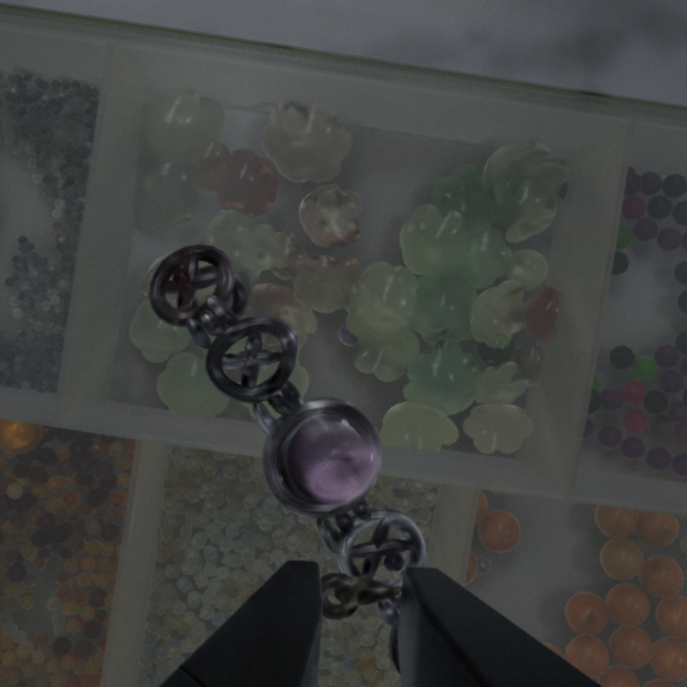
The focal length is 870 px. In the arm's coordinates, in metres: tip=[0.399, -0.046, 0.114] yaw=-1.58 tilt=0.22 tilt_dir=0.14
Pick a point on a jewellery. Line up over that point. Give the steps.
Jewellery: pixel (320, 433)
Going straight down, the gripper lands at: (342, 549)
Error right in the picture ≈ -0.004 m
Error up in the picture ≈ 0.018 m
Picture right, in the arm's axes = (cos(yaw), sin(yaw)) = (cos(-1.58), sin(-1.58)) = (-0.009, -1.000)
Picture up, in the arm's axes = (-sin(yaw), cos(yaw)) = (1.000, -0.009)
Move = error right × picture right + error up × picture up = -0.004 × (-0.009, -1.000) + 0.018 × (1.000, -0.009) = (0.018, 0.004) m
Target = tip + move = (0.399, -0.046) + (0.018, 0.004) = (0.417, -0.042) m
Length of the move = √(0.018² + 0.004²) = 0.018 m
Already lined up (within 0.02 m)? 0.018 < 0.02, so yes
